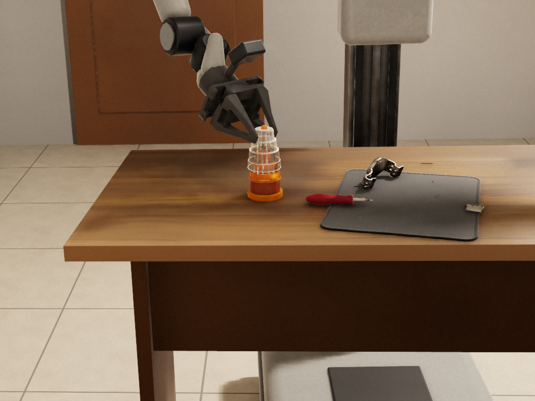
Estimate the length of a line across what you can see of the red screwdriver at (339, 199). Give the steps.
True span ≈ 9.0 cm
Edge pixels: (305, 199), (365, 199)
Span in pixels = 365 − 305 = 60 px
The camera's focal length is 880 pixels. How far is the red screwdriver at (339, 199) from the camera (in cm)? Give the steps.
Depth = focal length × true span ÷ span in pixels = 880 × 9.0 ÷ 60 = 132.0 cm
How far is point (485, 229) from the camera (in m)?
1.235
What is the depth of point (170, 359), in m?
1.713
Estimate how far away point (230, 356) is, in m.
2.364
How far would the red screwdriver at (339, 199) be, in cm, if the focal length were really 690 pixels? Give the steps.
Depth = focal length × true span ÷ span in pixels = 690 × 9.0 ÷ 60 = 103.5 cm
